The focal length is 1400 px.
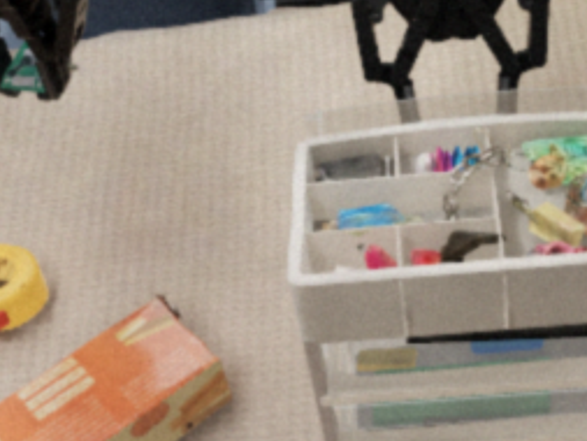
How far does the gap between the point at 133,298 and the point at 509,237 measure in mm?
373

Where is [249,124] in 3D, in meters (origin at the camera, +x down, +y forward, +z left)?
(-0.085, 1.246, 0.039)

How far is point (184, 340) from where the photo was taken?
1021 mm

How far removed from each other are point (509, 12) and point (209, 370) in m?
0.497

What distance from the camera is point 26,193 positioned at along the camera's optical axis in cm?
122.6

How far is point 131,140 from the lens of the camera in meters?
1.255

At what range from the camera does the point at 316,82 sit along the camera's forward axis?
1.274 meters

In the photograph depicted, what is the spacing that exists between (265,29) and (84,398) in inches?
18.49

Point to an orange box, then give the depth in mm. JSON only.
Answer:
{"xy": [100, 428], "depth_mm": 978}

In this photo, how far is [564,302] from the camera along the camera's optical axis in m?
0.803

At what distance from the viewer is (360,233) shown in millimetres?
838

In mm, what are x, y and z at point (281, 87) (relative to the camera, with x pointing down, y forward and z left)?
(-120, 1275, 10)

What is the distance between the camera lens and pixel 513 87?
3.228 feet

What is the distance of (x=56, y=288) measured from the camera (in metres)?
1.145
